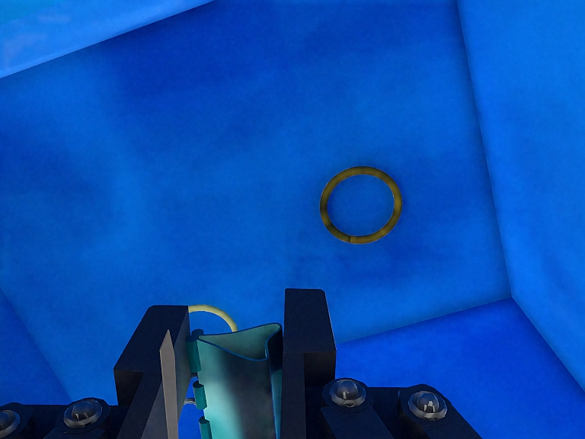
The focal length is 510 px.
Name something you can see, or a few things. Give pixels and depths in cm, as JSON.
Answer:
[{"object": "pale yellow rubber band", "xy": [217, 309], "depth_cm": 13.9}, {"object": "dark yellow rubber band", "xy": [382, 175], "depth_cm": 12.3}]

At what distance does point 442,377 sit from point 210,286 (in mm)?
63

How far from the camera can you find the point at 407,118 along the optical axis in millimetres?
120

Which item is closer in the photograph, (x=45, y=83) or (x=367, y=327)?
(x=45, y=83)

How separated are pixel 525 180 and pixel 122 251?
98 mm

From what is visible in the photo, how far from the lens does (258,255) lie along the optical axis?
0.440 feet

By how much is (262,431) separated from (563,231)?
0.07 metres

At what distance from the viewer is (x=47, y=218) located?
0.13 m

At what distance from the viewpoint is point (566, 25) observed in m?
0.07

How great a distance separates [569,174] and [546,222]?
0.02m

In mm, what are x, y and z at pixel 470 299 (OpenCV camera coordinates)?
(49, 22, 140)

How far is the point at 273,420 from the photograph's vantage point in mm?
91

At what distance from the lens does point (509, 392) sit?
0.11 metres

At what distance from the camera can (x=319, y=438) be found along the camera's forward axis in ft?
0.21

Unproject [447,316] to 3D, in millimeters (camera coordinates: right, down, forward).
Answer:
(43, 27, 141)

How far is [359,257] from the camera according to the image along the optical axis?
135mm

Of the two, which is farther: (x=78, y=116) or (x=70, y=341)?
(x=70, y=341)

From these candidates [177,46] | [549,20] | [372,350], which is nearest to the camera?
[549,20]
